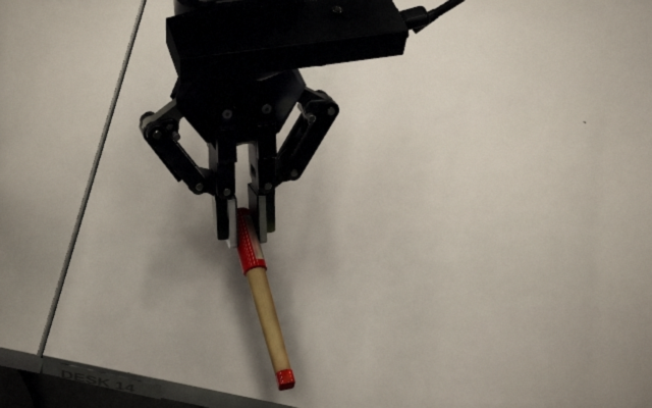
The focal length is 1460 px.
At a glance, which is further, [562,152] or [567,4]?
[567,4]

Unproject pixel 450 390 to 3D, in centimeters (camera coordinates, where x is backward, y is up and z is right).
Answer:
(-96.2, -12.3, 8.2)

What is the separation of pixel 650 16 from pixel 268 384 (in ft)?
1.52

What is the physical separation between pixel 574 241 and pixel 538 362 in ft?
0.35

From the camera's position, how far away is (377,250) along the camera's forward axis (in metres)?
1.01

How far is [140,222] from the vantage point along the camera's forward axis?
99.3 cm

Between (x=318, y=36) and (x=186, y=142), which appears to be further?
(x=186, y=142)

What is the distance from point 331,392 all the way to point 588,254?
0.22m

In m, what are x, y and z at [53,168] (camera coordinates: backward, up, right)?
(-1.005, 0.024, -0.188)

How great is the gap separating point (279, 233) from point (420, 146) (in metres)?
0.13

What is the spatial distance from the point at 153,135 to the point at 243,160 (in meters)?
0.14

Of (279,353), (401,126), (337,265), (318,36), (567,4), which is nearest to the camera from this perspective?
(318,36)

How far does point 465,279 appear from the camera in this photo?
1.01 meters

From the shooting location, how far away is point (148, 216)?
997mm

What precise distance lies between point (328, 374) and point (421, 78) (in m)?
0.26

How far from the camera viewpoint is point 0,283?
95.1 cm

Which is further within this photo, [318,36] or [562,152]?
[562,152]

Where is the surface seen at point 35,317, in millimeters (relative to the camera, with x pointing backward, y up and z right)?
(-942, -73, -188)

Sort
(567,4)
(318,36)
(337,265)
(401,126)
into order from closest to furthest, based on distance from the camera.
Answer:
(318,36) → (337,265) → (401,126) → (567,4)

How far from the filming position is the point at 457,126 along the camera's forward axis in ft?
3.55

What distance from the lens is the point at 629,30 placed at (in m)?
1.16

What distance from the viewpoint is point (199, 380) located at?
936 millimetres

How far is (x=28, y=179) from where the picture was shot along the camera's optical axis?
99.8cm
